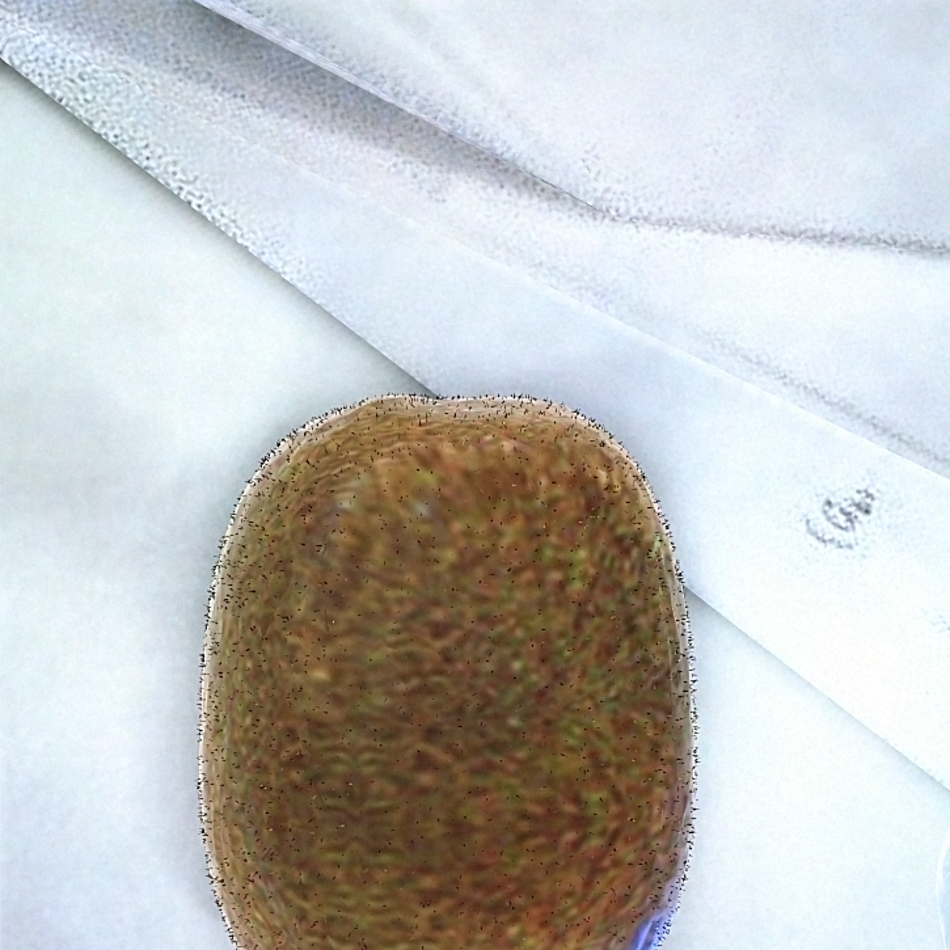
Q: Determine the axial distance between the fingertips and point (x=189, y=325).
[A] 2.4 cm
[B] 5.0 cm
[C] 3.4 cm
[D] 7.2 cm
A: [D]
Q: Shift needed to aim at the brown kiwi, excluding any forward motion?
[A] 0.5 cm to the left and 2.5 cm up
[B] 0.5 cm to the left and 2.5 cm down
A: [A]
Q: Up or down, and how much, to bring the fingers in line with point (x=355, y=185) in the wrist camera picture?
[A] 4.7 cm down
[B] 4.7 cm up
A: [B]
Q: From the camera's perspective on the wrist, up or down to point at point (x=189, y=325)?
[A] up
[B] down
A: [A]
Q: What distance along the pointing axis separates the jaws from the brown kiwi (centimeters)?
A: 0.8 cm
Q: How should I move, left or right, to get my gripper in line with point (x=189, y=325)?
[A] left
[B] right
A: [A]
